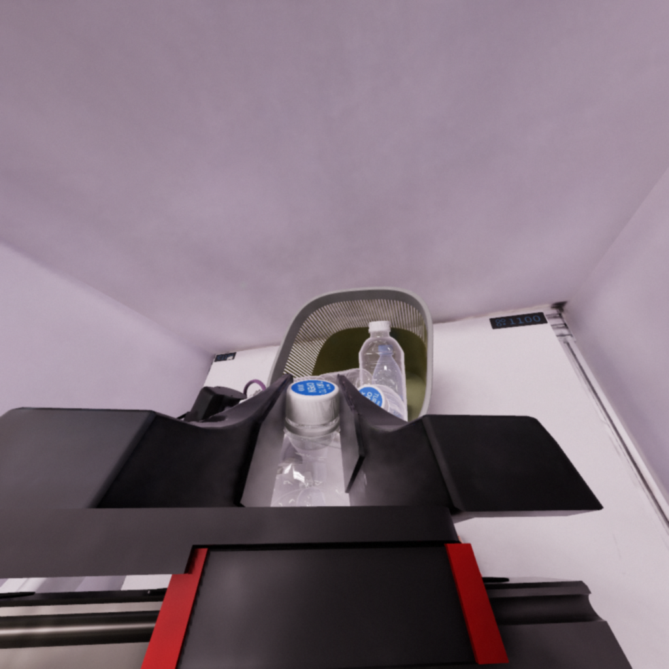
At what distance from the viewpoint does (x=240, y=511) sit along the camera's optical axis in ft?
0.080

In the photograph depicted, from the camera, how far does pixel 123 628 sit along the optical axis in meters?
0.023

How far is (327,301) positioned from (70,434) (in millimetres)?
405

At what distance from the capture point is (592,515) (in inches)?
14.11

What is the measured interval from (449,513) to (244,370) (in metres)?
0.889

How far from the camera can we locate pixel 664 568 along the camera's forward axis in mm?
312

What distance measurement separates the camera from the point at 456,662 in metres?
0.019

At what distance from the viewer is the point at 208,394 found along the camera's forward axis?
349 mm

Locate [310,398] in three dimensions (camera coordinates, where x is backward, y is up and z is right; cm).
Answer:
(-11.3, -3.2, -1.2)

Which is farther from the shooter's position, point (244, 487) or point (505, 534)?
point (505, 534)

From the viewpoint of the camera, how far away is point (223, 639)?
0.019 m

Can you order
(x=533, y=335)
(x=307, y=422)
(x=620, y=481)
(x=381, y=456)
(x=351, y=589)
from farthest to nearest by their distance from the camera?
(x=533, y=335), (x=620, y=481), (x=307, y=422), (x=381, y=456), (x=351, y=589)

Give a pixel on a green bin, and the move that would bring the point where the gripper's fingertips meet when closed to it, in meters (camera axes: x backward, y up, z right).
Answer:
(421, 358), offset (-0.335, -0.027, 0.198)

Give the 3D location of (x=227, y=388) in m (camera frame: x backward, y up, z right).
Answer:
(-0.404, -0.098, -0.195)

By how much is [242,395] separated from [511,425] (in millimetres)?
420

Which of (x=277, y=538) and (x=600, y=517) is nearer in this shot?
(x=277, y=538)

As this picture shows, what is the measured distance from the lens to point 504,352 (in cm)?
53.1

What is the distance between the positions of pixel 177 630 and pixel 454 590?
2.6 centimetres
